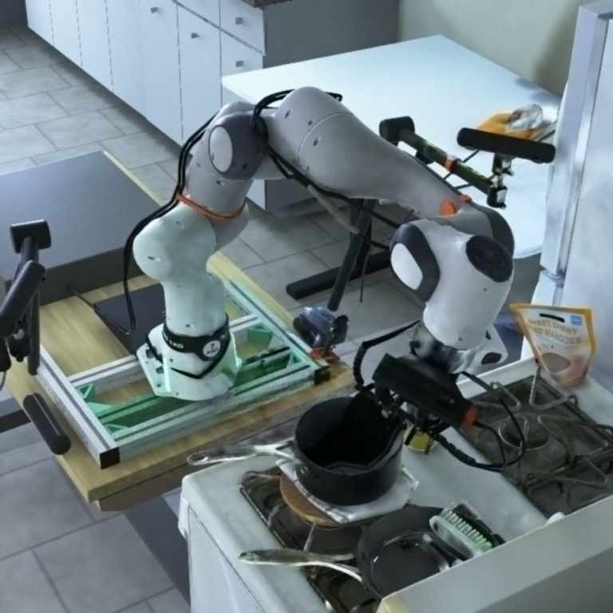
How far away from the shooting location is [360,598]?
1.67 m

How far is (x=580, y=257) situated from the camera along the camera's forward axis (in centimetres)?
205.8

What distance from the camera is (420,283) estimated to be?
149.8 centimetres

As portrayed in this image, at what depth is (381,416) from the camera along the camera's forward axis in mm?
1751

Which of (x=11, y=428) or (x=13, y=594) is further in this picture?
(x=11, y=428)

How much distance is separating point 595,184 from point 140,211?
117.4 centimetres

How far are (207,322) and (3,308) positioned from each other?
0.62 m

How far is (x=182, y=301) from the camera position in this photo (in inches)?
82.59

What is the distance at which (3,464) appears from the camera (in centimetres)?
321.4

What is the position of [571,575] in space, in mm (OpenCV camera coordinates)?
(314, 318, 1361)

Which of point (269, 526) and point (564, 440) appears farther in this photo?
point (564, 440)

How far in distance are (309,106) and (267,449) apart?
505 mm

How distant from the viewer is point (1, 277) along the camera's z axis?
2.49 metres

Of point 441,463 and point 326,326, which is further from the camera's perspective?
point 326,326

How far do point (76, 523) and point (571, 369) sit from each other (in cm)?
153.8

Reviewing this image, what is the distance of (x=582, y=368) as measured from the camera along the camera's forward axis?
2.03 metres

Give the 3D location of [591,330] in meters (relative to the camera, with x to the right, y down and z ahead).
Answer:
(0.483, 0.041, 1.954)

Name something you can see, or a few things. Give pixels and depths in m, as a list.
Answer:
- brown round wooden board (294, 503): 1.733 m
- dark grey frying pan (370, 543): 1.645 m
- black pot (372, 482): 1.687 m
- white scrubbing brush (475, 543): 1.621 m
- tall pale cabinet (560, 179): 2.049 m
- grate (268, 525): 1.749 m
